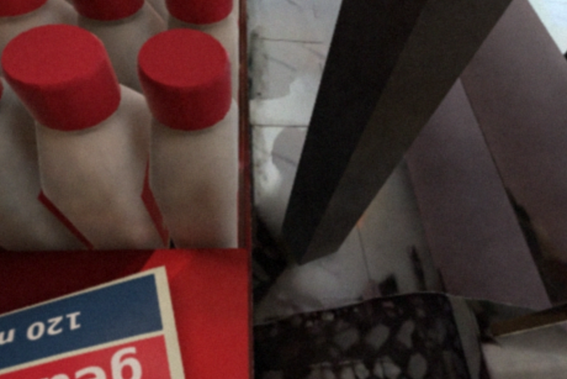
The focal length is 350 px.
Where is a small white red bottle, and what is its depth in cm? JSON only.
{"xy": [190, 154], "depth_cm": 12.8}
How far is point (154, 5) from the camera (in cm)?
19.4
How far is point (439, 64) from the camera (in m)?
0.432
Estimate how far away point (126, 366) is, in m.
0.134
